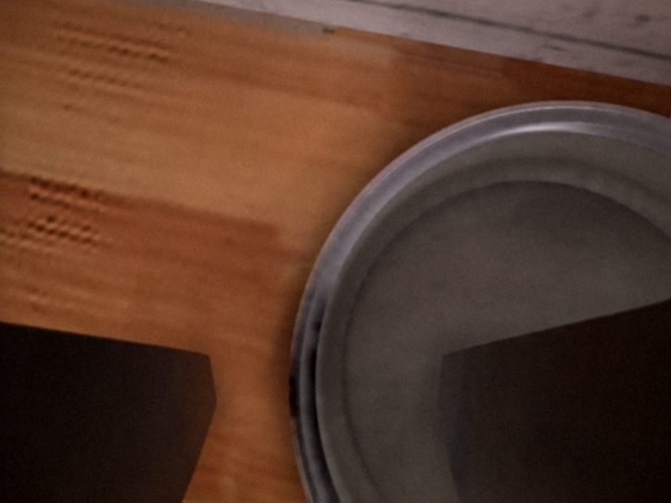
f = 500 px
To line up with the spot at pixel (x=415, y=280), the gripper must shift right.
From the fingertips, the distance to the spot at pixel (x=347, y=427) comes to 1 in.
Centering the tool tip on the spot at pixel (x=559, y=274) calls for a sideways translation of 2 in right.
The remaining forward travel before the fingers are even with the spot at pixel (x=559, y=274) is 1 in.
